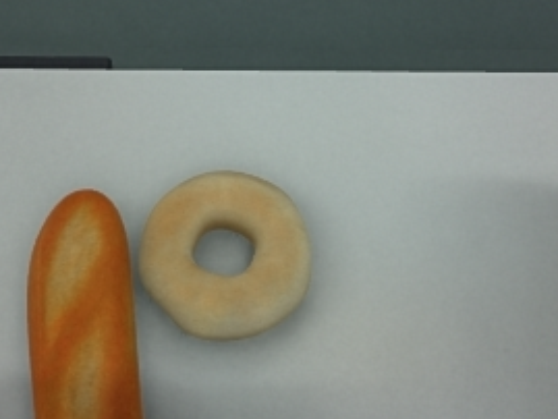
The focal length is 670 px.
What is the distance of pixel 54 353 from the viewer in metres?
0.347

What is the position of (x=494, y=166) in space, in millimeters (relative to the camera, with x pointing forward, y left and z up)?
(477, -147, 29)

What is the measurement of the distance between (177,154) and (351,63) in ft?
3.645

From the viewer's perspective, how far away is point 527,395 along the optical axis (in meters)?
0.399

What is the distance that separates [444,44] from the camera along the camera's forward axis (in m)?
1.561

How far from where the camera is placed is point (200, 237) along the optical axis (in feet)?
1.370

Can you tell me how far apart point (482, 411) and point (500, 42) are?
1337 mm

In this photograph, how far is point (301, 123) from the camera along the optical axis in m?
0.482

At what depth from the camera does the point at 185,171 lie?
1.490 feet

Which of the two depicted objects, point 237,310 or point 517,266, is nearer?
point 237,310

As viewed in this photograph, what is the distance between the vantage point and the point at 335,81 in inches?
19.79

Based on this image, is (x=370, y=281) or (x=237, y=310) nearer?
(x=237, y=310)

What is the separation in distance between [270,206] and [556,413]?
20.3cm

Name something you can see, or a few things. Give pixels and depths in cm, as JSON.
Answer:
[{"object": "orange brown baguette", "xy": [61, 303], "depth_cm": 36.2}, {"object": "tan ring bagel", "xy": [214, 308], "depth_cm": 37.9}]

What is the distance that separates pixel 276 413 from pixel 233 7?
1328 mm

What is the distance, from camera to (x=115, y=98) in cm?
47.9

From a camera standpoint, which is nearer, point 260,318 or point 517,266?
point 260,318

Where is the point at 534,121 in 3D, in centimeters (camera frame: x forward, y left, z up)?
(49.9, -18.0, 6.2)
